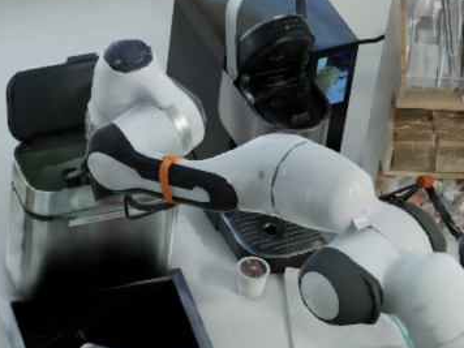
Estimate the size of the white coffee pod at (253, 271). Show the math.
True size ≈ 6.0 cm
Edges: (253, 256), (253, 297)
Size in pixels = 297 - 256 = 41 px
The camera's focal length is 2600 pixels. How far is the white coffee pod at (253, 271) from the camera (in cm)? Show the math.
Depth = focal length · true size / size in pixels = 2600 · 6.0 / 41 = 380.5 cm
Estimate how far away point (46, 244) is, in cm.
376.9
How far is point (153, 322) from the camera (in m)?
4.011
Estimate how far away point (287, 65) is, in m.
3.815
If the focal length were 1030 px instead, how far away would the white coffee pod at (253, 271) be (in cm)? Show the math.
Depth = focal length · true size / size in pixels = 1030 · 6.0 / 41 = 150.7 cm
